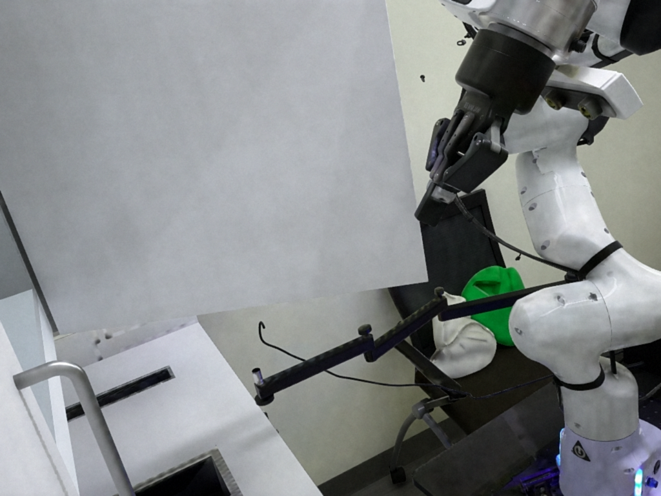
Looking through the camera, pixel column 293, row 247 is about 27.5 inches away.
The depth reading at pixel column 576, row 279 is 53.3 inches.
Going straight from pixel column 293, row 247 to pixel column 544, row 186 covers 19.1 inches.
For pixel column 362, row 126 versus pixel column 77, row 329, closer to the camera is pixel column 362, row 126.
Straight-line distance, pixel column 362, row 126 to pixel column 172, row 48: 7.9 inches.
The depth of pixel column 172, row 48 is 24.5 inches.
